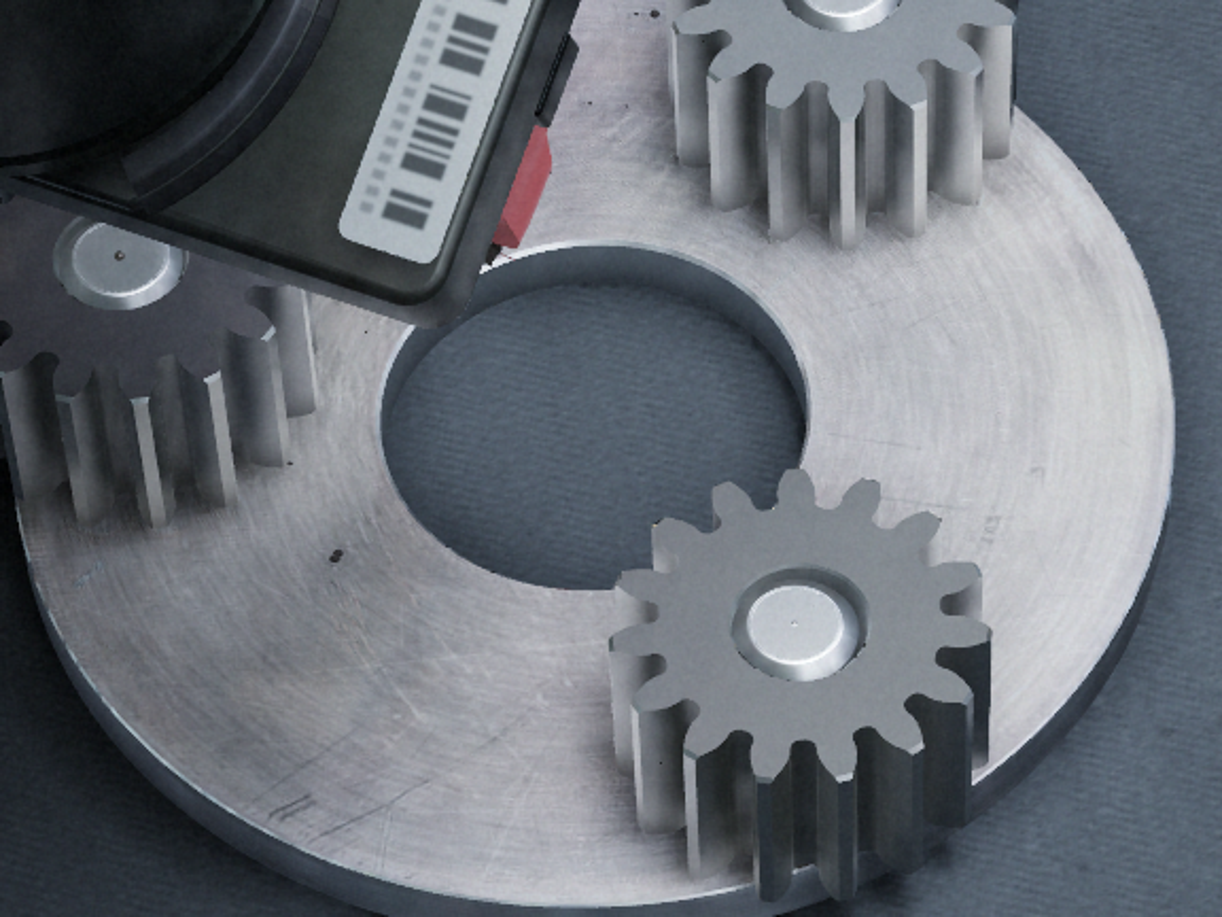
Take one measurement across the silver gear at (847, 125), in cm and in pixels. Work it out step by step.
Actual size ~ 4.1 cm
Endpoints: (677, 125), (1013, 125)
Apparent size = 1013 - 677 = 336 px
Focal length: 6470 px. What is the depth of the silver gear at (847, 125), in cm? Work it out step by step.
Distance from the camera = focal length * actual size / apparent size = 6470 * 4.1 / 336 = 78.9 cm
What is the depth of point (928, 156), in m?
0.777
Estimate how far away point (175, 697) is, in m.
0.741
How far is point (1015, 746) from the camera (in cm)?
73.6
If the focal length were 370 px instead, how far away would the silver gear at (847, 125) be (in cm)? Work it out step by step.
Distance from the camera = focal length * actual size / apparent size = 370 * 4.1 / 336 = 4.5 cm
